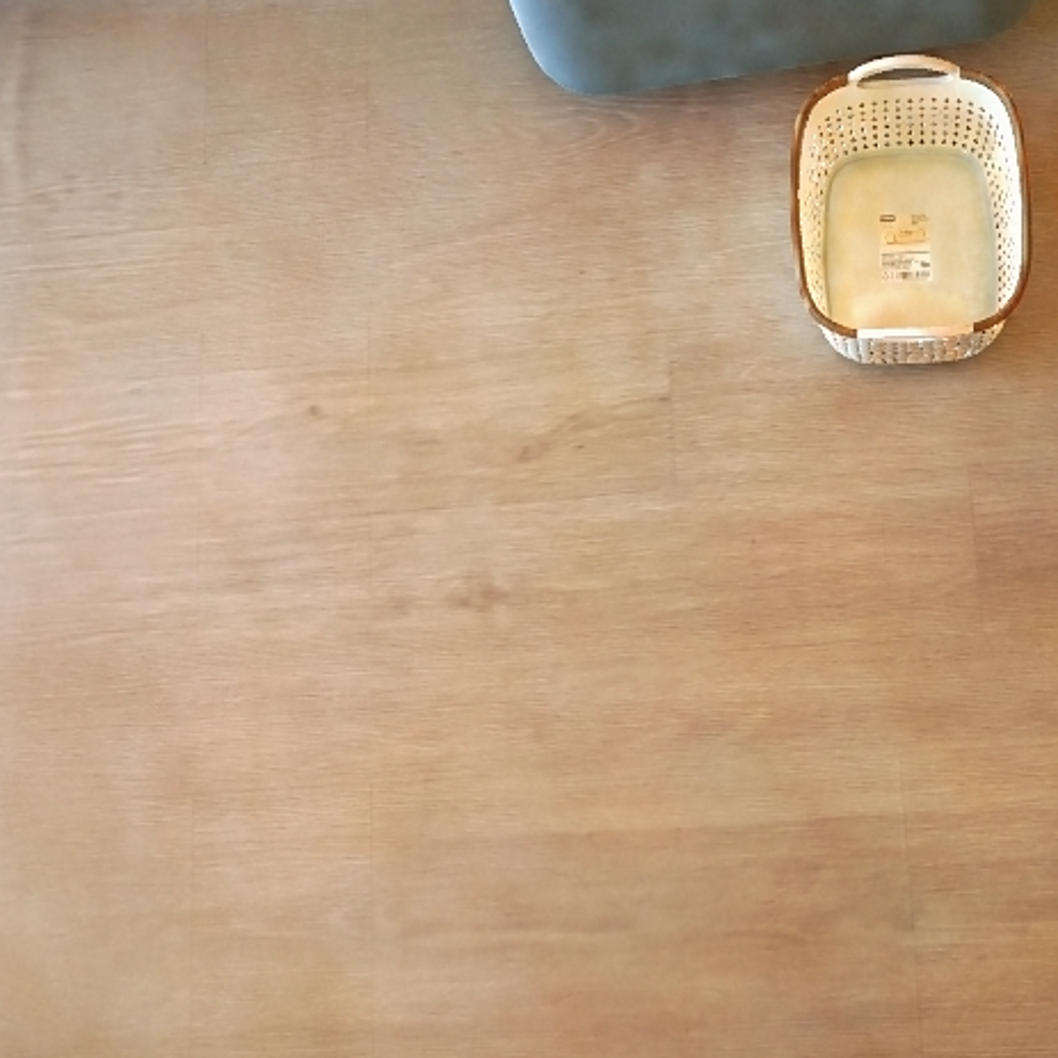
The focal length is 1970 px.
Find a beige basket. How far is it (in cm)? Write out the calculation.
Location: (917, 218)
Edge pixels: (910, 54), (910, 363)
Size in the image = 363 − 54 = 309 px
Actual size ≈ 31.3 cm
Depth = focal length × actual size ÷ size in the image = 1970 × 31.3 ÷ 309 = 199.6 cm
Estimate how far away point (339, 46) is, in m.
2.29
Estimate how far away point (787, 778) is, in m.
2.01
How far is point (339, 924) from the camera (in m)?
2.04
